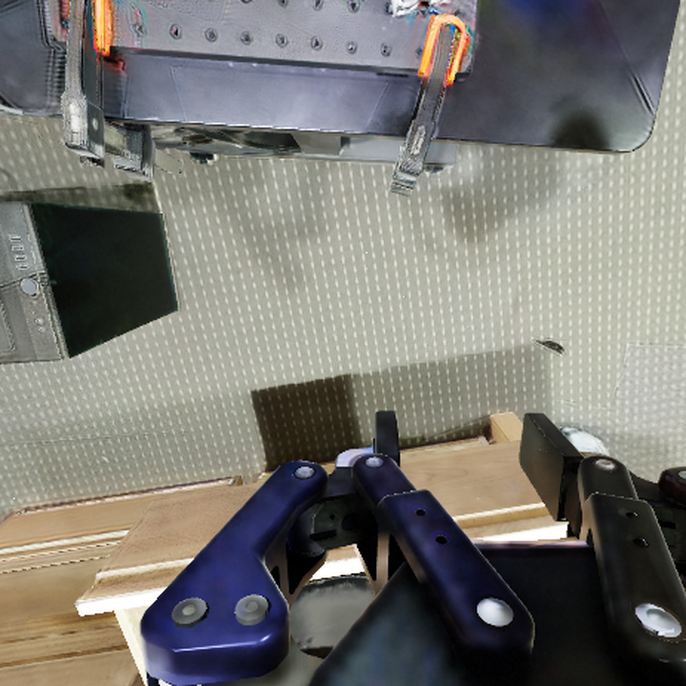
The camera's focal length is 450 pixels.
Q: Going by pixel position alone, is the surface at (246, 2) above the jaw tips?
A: Yes.
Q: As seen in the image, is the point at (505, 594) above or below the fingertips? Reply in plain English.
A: The point at (505, 594) appears below the fingertips in the image.
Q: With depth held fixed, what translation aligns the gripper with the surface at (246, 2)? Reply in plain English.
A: 125 mm left and 223 mm up to line up with the surface at (246, 2).
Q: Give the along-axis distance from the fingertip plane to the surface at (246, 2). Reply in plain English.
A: About 229 mm, forward only.
